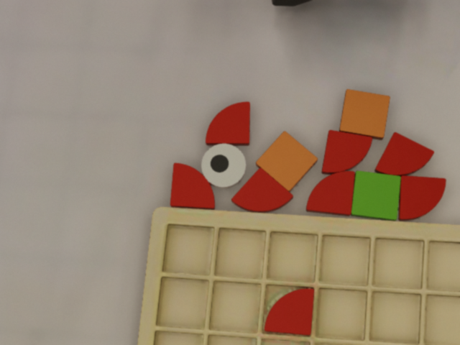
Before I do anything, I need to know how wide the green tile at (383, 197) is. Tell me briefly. It's about 0.025m across.
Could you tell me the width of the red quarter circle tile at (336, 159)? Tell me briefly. Maybe 0.022m.
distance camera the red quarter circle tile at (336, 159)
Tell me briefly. Estimated at 0.498m.
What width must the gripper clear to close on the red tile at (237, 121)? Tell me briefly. Maybe 0.022m.
